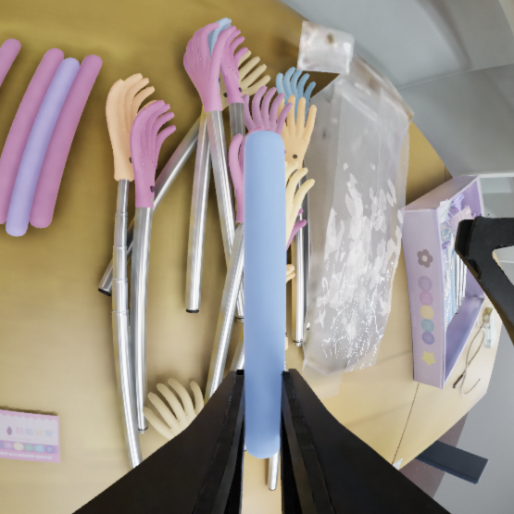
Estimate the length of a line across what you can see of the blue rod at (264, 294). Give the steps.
Real span ≈ 1.3 cm
Edge pixels: (243, 294), (285, 294)
Span in the image = 285 - 243 = 42 px
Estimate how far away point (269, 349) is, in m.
0.086
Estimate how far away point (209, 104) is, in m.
0.144
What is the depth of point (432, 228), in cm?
29.3
